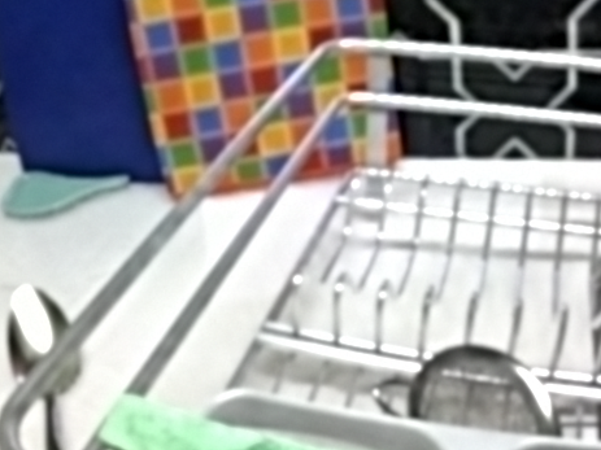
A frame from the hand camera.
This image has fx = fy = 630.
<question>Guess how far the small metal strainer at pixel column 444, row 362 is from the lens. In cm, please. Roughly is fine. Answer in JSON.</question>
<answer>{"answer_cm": 27}</answer>
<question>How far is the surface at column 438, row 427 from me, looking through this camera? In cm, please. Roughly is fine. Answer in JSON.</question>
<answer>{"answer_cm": 17}</answer>
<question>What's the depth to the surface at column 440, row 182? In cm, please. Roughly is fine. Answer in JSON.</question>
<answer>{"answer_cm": 47}</answer>
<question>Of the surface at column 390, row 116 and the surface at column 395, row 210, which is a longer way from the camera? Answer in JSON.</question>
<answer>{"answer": "surface at column 390, row 116"}</answer>
